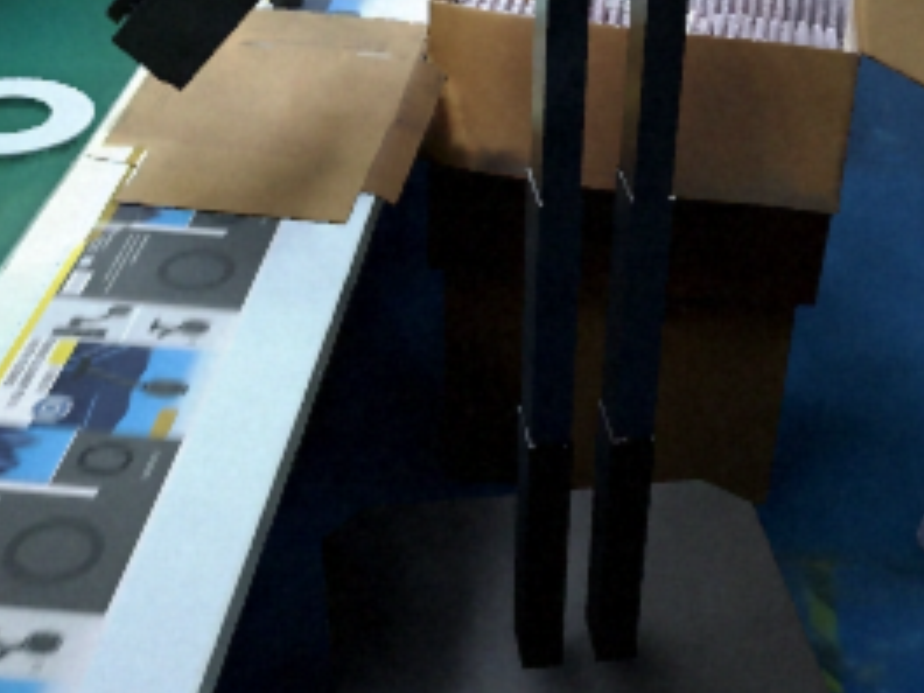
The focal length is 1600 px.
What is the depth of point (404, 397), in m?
2.850
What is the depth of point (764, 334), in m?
2.473
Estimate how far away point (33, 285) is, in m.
1.636
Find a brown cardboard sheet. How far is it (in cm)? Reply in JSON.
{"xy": [288, 106], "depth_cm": 198.1}
